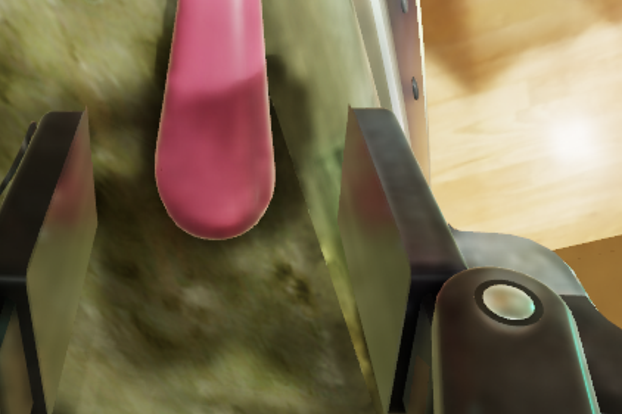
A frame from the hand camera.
I want to touch pixel column 156, row 363. How should I move, in my own frame?
(A) left by 0.014 m, down by 0.073 m, forward by 0.028 m
(B) left by 0.014 m, up by 0.073 m, forward by 0.028 m
Answer: A
I want to touch pixel column 58, row 64. How should I move, in my own frame?
(A) left by 0.029 m, up by 0.004 m, forward by 0.028 m
(B) right by 0.029 m, up by 0.004 m, forward by 0.028 m
Answer: A
I want to touch pixel column 130, row 18. How should I move, in my own frame?
Answer: left by 0.015 m, up by 0.013 m, forward by 0.028 m
Give me the fingertip distance to the pink plastic knife.
Answer: 0.016 m
